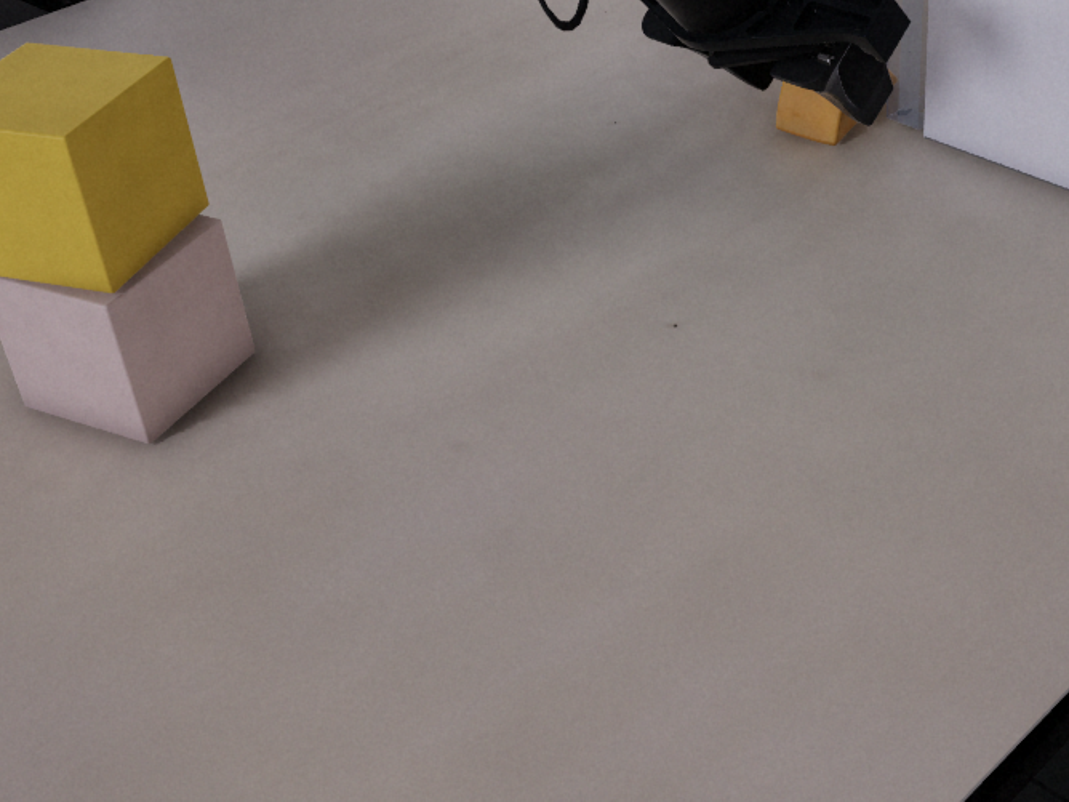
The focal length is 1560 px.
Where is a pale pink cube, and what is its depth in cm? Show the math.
Pixel: (53, 344)
Endpoints: (12, 371), (244, 311)
Apparent size = √((244 - 12)² + (371 - 311)²) = 240 px
Physical size ≈ 8.3 cm
Depth = focal length × physical size / apparent size = 1560 × 8.3 / 240 = 54.0 cm
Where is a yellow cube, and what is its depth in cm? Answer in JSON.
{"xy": [111, 181], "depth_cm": 51.4}
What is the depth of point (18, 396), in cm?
58.0
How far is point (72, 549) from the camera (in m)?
0.51
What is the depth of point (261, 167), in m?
0.72
